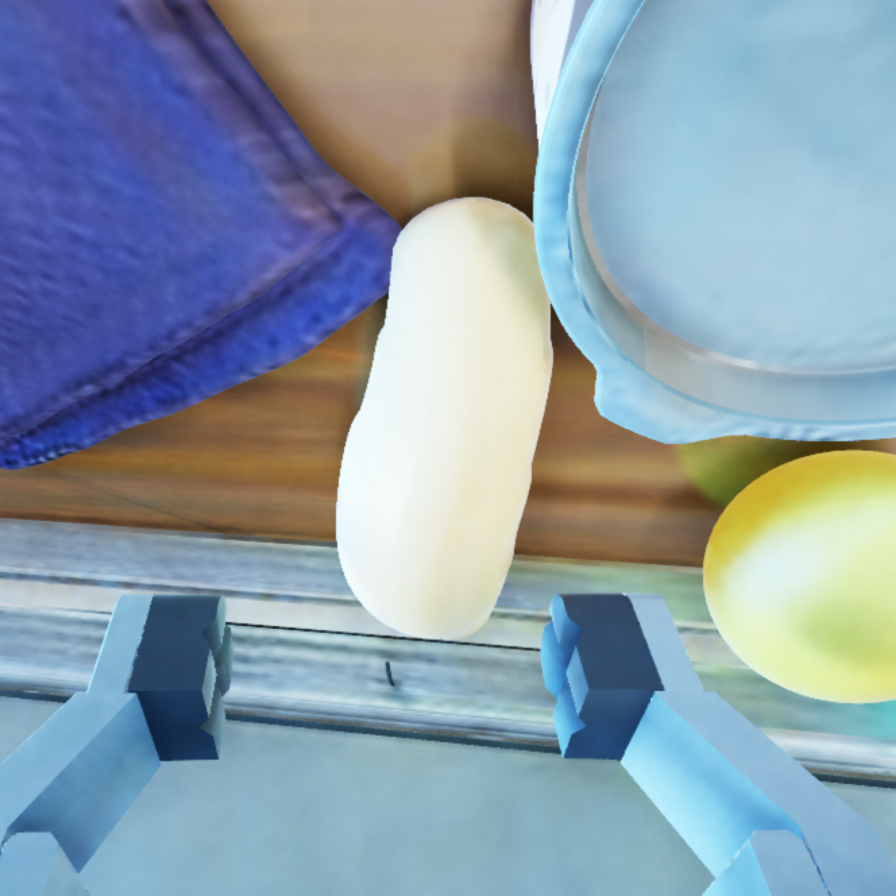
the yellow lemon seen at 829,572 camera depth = 0.10 meters
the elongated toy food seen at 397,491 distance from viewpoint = 0.11 meters
